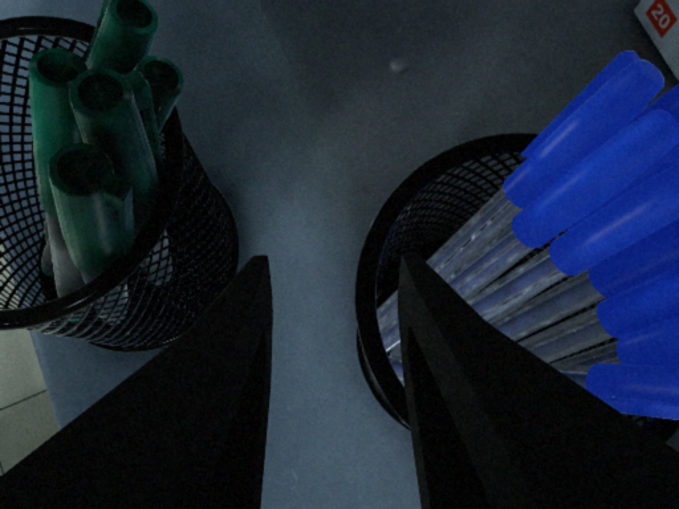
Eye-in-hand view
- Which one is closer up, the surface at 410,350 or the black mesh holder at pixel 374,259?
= surface at 410,350
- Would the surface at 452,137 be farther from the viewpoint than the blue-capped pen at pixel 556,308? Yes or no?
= Yes.
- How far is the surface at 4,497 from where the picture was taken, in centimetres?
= 5.1
